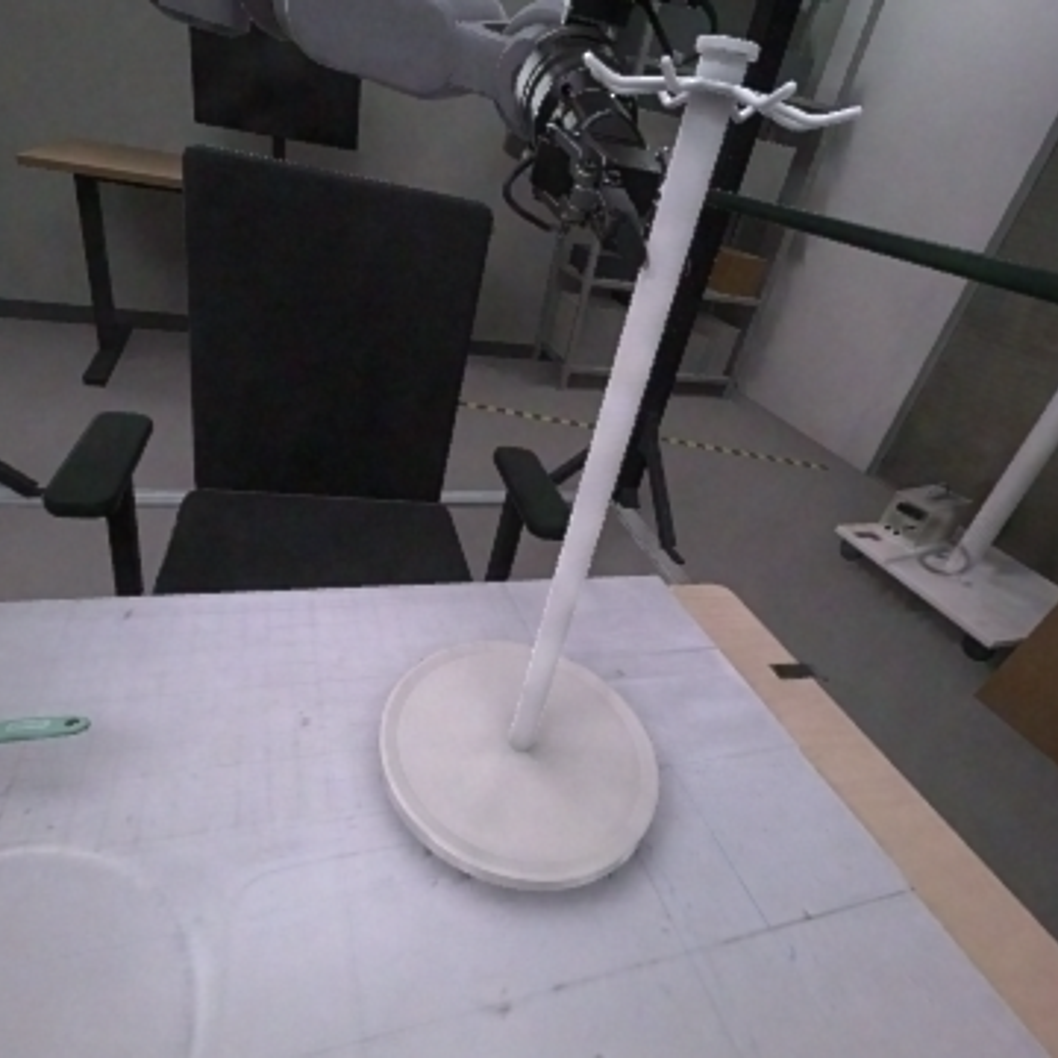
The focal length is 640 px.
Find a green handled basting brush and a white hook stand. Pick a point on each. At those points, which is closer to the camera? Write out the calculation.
Green handled basting brush: pixel (42, 724), depth ≈ 39.8 cm
White hook stand: pixel (556, 797), depth ≈ 44.4 cm
Depths: 39.8 < 44.4
Closer to the camera: green handled basting brush
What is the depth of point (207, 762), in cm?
44.7
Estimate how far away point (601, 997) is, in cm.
36.4
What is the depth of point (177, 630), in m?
0.547
